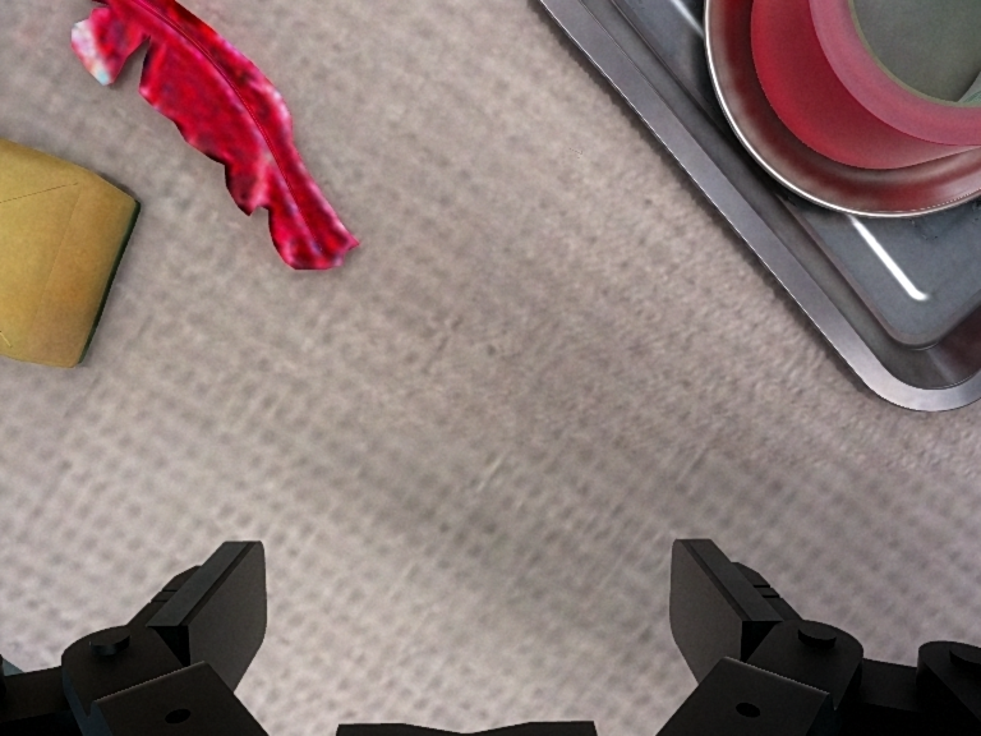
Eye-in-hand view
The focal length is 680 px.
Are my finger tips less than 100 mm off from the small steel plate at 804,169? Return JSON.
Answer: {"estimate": false}
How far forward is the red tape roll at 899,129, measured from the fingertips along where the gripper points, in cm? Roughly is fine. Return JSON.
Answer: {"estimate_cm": 7}
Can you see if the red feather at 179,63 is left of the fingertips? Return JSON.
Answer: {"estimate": true}
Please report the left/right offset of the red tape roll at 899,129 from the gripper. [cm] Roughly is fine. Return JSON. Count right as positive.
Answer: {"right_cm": 13}
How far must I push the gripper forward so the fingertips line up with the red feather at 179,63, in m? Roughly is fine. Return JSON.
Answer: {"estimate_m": 0.12}
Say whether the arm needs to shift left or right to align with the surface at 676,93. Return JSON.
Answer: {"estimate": "right"}
